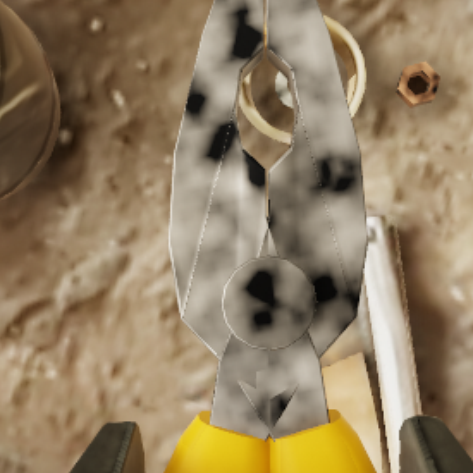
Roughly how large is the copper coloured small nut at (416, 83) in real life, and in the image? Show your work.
Actual size: about 1.5 cm
Opposite edges: (402, 69), (432, 99)
Size in pixels = sqrt((432 - 402)^2 + (99 - 69)^2) = 42 px
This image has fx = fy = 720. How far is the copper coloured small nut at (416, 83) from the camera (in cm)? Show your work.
Distance from the camera = focal length * actual size / size in pixels = 720 * 1.5 / 42 = 25.7 cm
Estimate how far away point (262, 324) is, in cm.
9.7
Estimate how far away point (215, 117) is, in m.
0.096
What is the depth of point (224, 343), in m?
0.098
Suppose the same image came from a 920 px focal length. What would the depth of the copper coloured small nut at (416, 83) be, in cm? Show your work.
Distance from the camera = focal length * actual size / size in pixels = 920 * 1.5 / 42 = 32.9 cm
